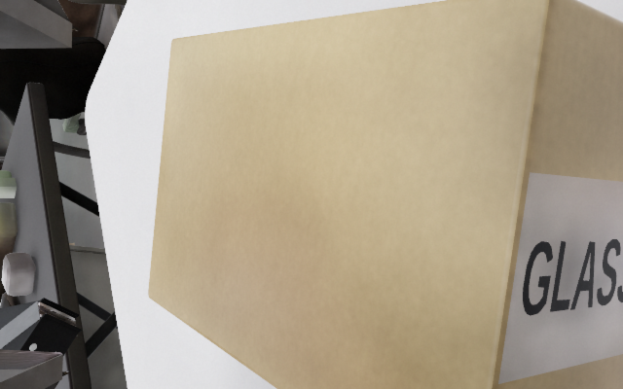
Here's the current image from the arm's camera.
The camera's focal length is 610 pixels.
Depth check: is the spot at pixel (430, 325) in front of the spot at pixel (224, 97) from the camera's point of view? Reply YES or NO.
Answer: YES
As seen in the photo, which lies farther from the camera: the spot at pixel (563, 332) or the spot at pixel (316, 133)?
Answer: the spot at pixel (316, 133)
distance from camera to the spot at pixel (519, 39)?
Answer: approx. 0.15 m
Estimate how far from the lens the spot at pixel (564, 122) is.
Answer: approx. 0.16 m
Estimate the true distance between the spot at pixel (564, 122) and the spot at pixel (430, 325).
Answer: approx. 0.07 m
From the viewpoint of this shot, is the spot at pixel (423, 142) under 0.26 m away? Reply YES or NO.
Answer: YES
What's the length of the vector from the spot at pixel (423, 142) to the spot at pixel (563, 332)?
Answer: approx. 0.07 m
